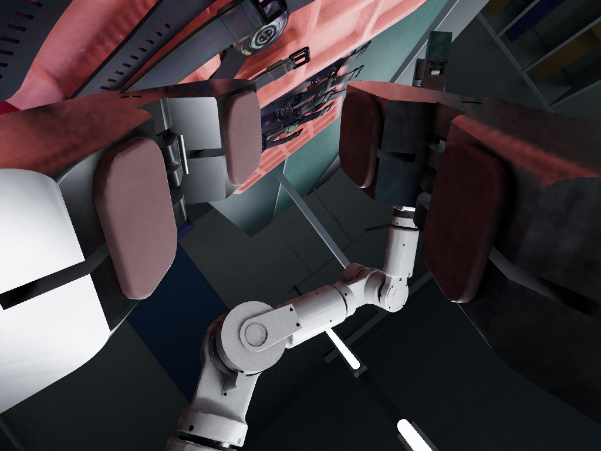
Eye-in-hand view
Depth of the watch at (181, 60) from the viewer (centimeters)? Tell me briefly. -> I'd say 16.9 cm.
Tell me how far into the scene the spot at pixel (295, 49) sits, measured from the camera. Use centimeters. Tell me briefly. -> The camera is 25.5 cm from the spot at pixel (295, 49).
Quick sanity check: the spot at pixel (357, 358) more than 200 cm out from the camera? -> No
